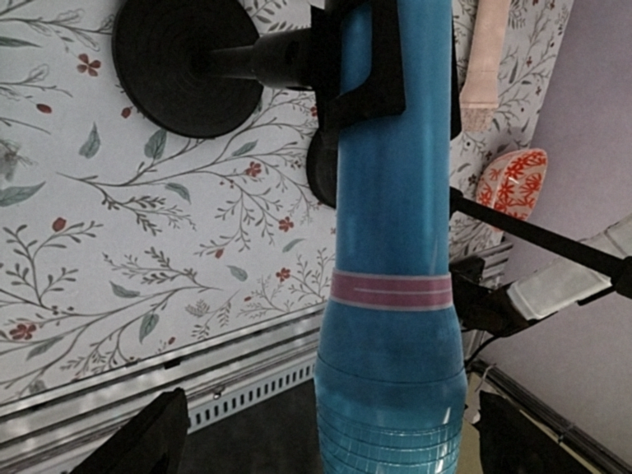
How far is the beige microphone seen at (494, 28) to the black stand seen at (205, 91)? Answer: From the beige microphone seen at (494, 28) to the black stand seen at (205, 91) it is 341 mm.
What's the distance between pixel (99, 215) and pixel (378, 388)? Answer: Going straight from pixel (99, 215) to pixel (378, 388) covers 276 mm.
What depth does the camera see the black stand seen at (205, 91) at? Answer: The black stand seen at (205, 91) is at a depth of 268 mm.
Pixel (533, 451) or the beige microphone seen at (494, 28): which one is nearer the camera? Answer: Between pixel (533, 451) and the beige microphone seen at (494, 28), the lens is nearest to pixel (533, 451).
Which of the two, pixel (482, 109) or pixel (350, 146), is further from the camera? Answer: Checking pixel (482, 109) against pixel (350, 146), the farther from the camera turns out to be pixel (482, 109).
Pixel (482, 109) from pixel (350, 146), distance? Answer: distance from pixel (482, 109) to pixel (350, 146) is roughly 400 mm
What's the distance to pixel (437, 288) from the camera position? Answer: From the viewpoint of this photo, pixel (437, 288) is 92 mm away.
Could you figure out which of pixel (99, 215) and pixel (378, 388) is farther away? Answer: Between pixel (99, 215) and pixel (378, 388), the greater distance from the camera belongs to pixel (99, 215).
